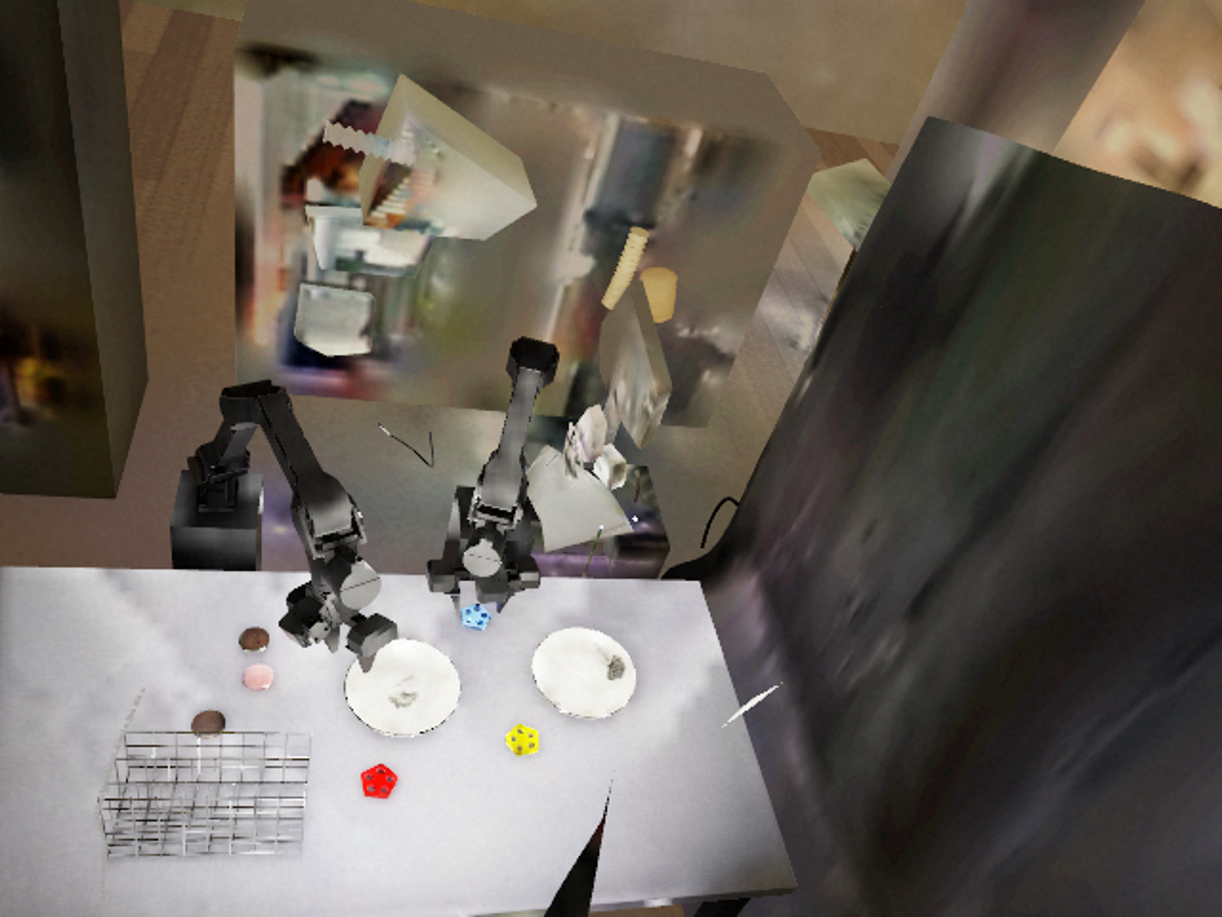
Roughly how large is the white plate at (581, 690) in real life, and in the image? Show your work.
True span ≈ 17.6 cm
Opposite edges: (533, 673), (635, 673)
Apparent span = 635 - 533 = 102 px
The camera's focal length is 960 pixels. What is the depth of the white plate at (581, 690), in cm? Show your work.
Distance = focal length * true span / apparent span = 960 * 17.6 / 102 = 165.6 cm
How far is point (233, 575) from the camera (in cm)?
160.8
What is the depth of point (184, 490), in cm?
171.8
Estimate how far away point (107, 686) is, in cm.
141.1
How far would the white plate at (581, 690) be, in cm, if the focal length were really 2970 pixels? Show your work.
Distance = focal length * true span / apparent span = 2970 * 17.6 / 102 = 512.5 cm
